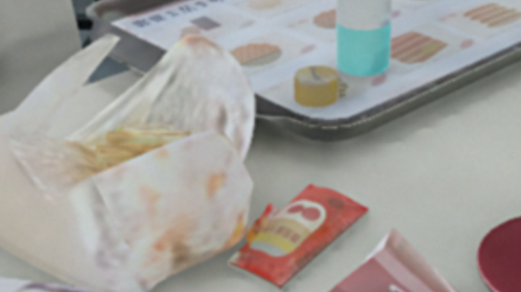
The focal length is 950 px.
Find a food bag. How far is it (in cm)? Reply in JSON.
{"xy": [134, 243], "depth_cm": 44.1}
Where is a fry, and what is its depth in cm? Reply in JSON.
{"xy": [139, 139], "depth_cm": 52.2}
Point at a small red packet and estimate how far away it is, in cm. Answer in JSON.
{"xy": [317, 213], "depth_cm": 49.0}
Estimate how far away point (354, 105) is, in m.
0.61
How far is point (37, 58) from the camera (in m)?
0.92
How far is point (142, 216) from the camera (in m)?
0.44
